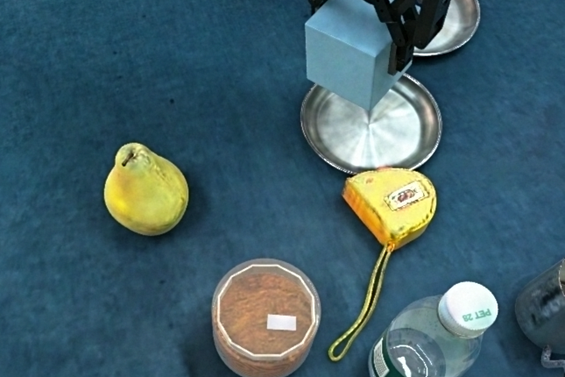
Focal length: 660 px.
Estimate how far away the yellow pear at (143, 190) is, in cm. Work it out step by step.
Real size ≈ 7.2 cm
Endpoints: (111, 171), (182, 215)
Size in pixels = √((182 − 111)² + (215 − 171)²) = 84 px
Distance = focal length × real size / size in pixels = 660 × 7.2 / 84 = 56.6 cm
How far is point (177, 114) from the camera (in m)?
0.672
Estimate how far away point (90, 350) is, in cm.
56.4
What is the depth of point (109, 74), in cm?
69.4
